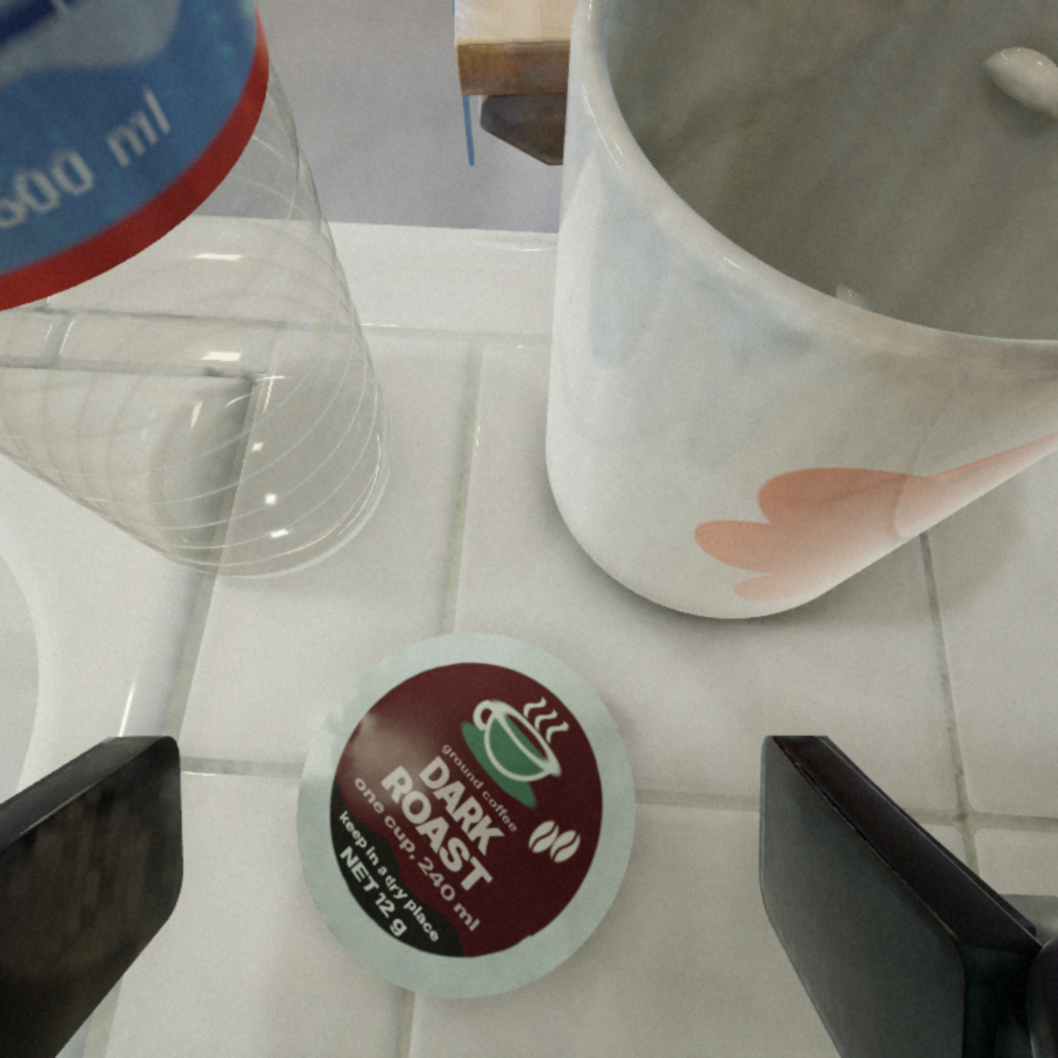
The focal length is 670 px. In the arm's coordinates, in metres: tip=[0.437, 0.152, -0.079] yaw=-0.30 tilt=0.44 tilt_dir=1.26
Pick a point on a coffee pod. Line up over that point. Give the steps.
Coffee pod: pixel (475, 830)
Going straight down, the gripper lands at: (475, 783)
Error right in the image ~ 0.001 m
Error up in the image ~ -0.006 m
Image right, in the arm's axes = (cos(yaw), sin(yaw)) = (cos(-0.30), sin(-0.30)) = (0.955, -0.296)
Image up, in the arm's axes = (-sin(yaw), cos(yaw)) = (0.296, 0.955)
Move = error right * image right + error up * image up = 0.001 * (0.955, -0.296) + (-0.006) * (0.296, 0.955) = (-0.001, -0.006) m
Target = tip + move = (0.437, 0.152) + (-0.001, -0.006) = (0.436, 0.146) m
Distance to move = sqrt((-0.001)**2 + (-0.006)**2) = 0.006 m
Lined up already (within 0.02 m)? 0.006 < 0.02, so yes
